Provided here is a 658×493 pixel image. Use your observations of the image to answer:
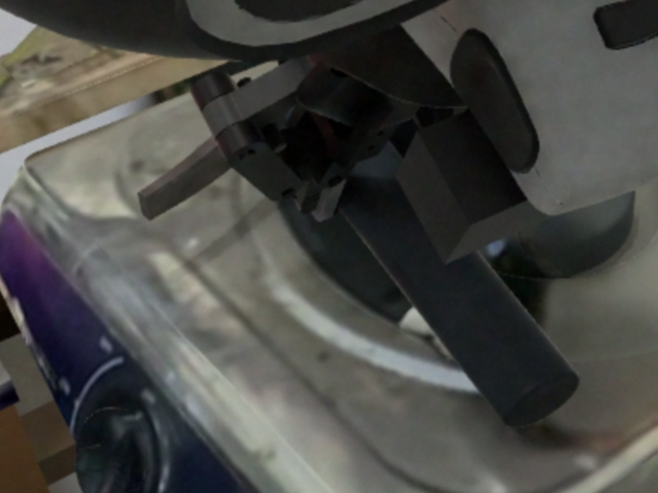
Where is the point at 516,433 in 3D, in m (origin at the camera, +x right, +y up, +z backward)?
(0.062, -0.063, -0.421)

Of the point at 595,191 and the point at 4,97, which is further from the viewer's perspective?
the point at 4,97

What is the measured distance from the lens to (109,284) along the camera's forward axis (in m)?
0.494

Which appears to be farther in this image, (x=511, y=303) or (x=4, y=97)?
(x=4, y=97)

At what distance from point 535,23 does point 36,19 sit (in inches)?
4.40

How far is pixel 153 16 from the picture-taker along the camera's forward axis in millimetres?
179

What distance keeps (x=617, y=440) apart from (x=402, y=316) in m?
0.090

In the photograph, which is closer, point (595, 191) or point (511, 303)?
point (595, 191)

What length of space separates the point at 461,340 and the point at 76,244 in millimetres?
180

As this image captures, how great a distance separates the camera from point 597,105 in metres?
0.263

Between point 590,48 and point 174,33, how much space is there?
0.366 ft

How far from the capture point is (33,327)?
52.5cm

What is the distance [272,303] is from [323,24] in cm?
28.2

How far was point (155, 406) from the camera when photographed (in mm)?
465

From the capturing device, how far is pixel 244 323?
0.467 m

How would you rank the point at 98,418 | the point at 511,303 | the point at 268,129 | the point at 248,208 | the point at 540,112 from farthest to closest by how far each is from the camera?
the point at 248,208 → the point at 98,418 → the point at 511,303 → the point at 268,129 → the point at 540,112

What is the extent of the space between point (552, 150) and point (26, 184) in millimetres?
329

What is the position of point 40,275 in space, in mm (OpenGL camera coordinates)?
(-115, -12, -525)

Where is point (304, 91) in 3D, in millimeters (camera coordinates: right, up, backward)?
(-7, 43, -356)

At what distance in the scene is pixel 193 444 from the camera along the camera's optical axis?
448 millimetres

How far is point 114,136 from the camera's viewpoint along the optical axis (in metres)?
0.554

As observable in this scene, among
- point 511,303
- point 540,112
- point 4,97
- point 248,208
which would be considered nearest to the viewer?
point 540,112

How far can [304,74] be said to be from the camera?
1.181 feet
